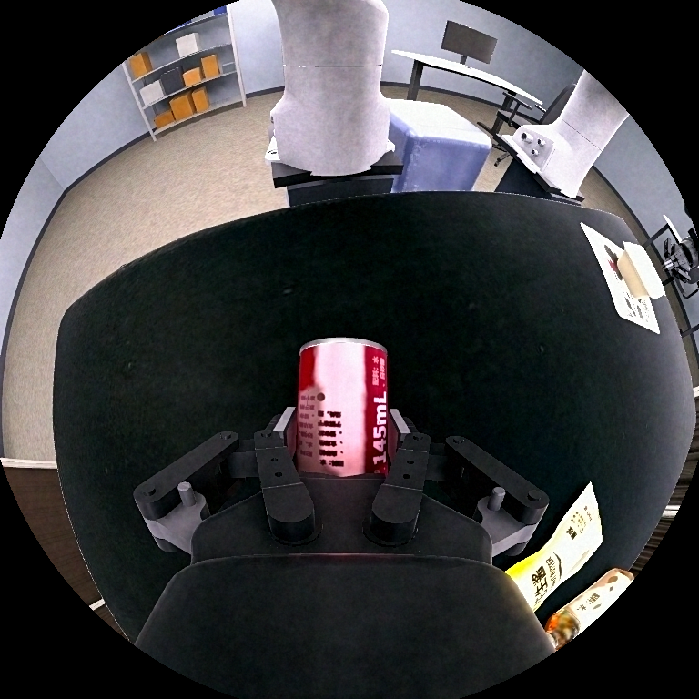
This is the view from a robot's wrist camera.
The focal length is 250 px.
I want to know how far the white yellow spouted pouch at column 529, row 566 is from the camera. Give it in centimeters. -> It's roughly 12.9 centimeters from the lens.
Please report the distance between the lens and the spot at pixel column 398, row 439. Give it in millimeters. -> I'd say 116 millimeters.
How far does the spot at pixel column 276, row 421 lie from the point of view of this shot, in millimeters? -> About 133 millimeters from the camera.
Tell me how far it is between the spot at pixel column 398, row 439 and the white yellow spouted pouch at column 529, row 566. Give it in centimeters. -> Roughly 21.7 centimeters.
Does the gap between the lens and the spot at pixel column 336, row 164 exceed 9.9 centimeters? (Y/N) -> Y.
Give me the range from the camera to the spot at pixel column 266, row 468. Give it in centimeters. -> I'd estimate 7.3 centimeters.
